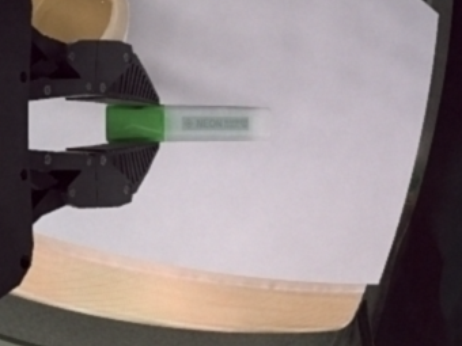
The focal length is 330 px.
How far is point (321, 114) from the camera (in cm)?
42.3
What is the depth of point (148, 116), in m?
0.20
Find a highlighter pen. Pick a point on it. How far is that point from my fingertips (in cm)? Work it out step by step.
Where the fingertips would meet: pixel (139, 123), depth ≈ 20.3 cm
Highlighter pen: pixel (188, 130), depth ≈ 20.8 cm
Ahead = object depth - fingertip depth = 20.8 - 20.3 = 0.5 cm
Right of the fingertips ≈ 3.1 cm
Down from the fingertips ≈ 0.5 cm
Straight-line distance = sqrt(ahead^2 + right^2 + down^2) = sqrt(0.5^2 + 3.1^2 + 0.5^2) = 3.2 cm
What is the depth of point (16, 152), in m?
0.07
